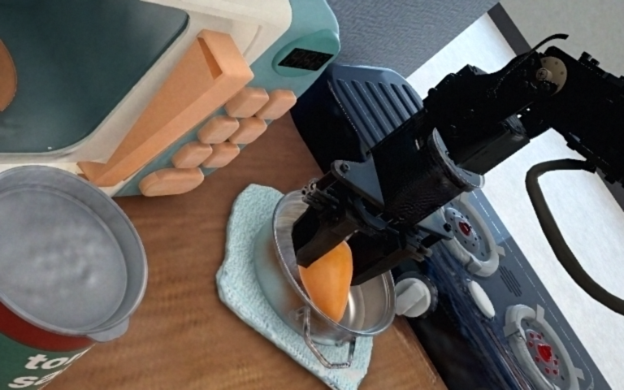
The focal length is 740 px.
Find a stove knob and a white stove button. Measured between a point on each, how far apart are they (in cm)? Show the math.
Stove knob: pixel (411, 288), depth ≈ 51.9 cm
White stove button: pixel (479, 296), depth ≈ 53.2 cm
Difference across the image ≈ 5.2 cm
Depth difference = 53.2 - 51.9 = 1.3 cm
Distance = √(difference across the image² + depth difference²) = √(5.2² + 1.3²) = 5.4 cm
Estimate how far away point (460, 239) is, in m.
0.567
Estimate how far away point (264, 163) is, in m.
0.524
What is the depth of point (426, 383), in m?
0.513
